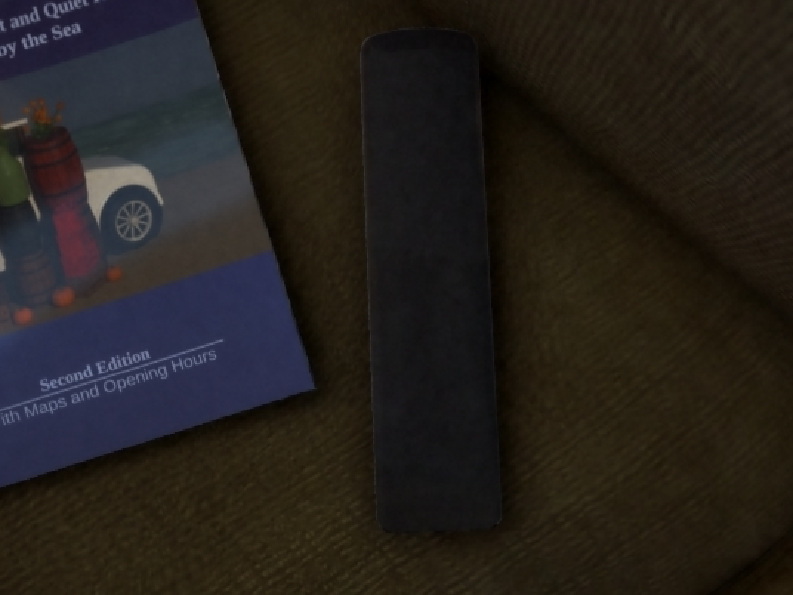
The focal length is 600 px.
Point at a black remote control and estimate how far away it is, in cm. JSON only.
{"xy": [412, 404], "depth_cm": 21.1}
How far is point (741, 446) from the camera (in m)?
0.224
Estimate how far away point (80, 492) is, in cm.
22.7
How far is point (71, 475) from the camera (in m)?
0.227
